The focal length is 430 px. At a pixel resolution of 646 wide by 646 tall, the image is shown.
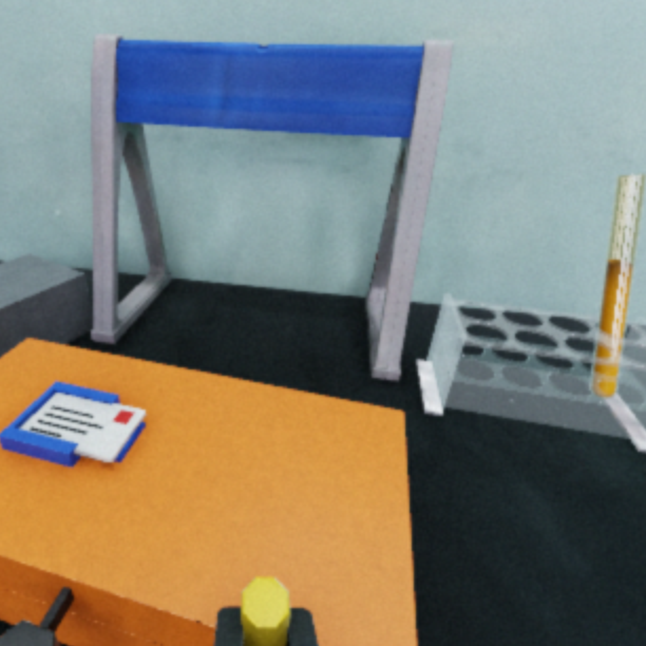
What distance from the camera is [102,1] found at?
0.393 meters

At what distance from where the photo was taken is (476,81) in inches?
17.95

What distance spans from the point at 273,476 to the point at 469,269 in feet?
1.371

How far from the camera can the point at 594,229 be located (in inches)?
21.28

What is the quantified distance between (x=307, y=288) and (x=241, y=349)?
0.569 feet

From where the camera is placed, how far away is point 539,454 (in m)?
0.364

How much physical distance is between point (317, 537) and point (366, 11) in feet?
1.505

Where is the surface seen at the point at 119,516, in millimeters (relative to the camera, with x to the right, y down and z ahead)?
(-101, 88, 184)

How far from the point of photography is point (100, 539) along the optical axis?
0.568 ft

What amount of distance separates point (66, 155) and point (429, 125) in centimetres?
42.6

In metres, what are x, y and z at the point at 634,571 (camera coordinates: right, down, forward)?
(0.166, 0.141, 0.294)

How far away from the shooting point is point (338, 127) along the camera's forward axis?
1.169 feet

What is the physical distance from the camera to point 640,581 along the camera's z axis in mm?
289

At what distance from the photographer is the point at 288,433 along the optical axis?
0.809 ft
